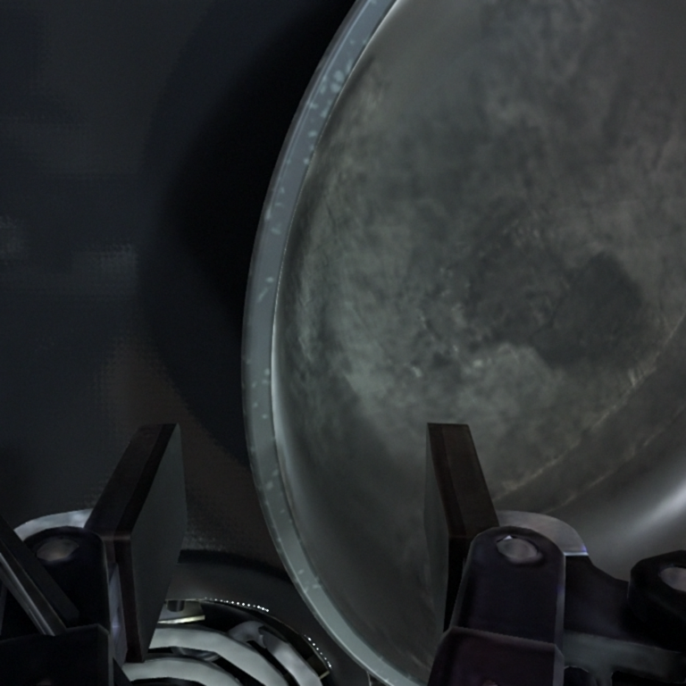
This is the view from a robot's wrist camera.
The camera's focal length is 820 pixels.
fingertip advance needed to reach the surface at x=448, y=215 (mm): 116
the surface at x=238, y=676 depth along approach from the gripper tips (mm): 133
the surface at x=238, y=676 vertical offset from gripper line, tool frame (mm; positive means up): -164
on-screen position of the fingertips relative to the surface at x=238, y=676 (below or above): above
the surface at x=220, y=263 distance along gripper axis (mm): 106
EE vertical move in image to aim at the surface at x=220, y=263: up
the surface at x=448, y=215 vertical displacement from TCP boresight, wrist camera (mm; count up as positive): +25
